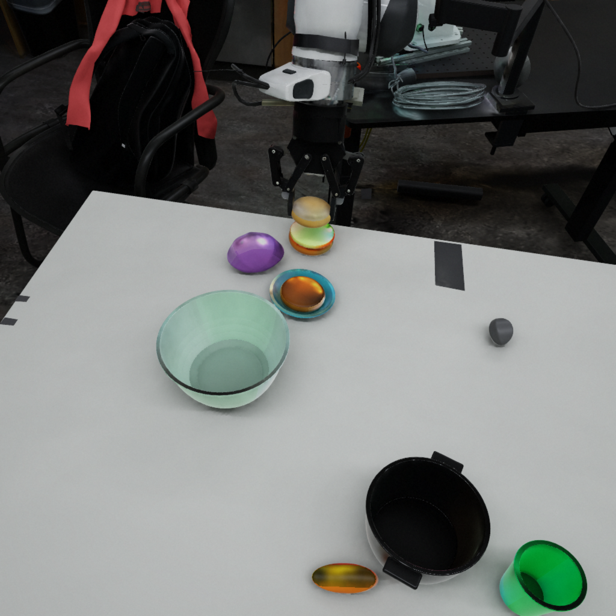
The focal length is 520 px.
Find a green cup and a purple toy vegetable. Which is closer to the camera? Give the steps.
Green cup: pixel (548, 575), depth ≈ 53.3 cm
Purple toy vegetable: pixel (249, 245), depth ≈ 77.8 cm
Depths: 53.3 < 77.8
Closer to the camera: green cup
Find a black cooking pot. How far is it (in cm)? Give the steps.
Pixel: (444, 532)
Edges: (370, 546), (478, 492)
Span in pixels = √((478 - 370)² + (546 - 492)²) = 121 px
Actual span ≈ 12.3 cm
Depth = focal length × actual span / span in pixels = 520 × 12.3 / 121 = 52.9 cm
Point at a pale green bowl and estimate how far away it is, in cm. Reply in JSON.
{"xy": [210, 341], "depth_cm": 72.2}
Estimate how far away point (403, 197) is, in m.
2.242
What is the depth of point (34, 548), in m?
0.553
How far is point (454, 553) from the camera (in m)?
0.566
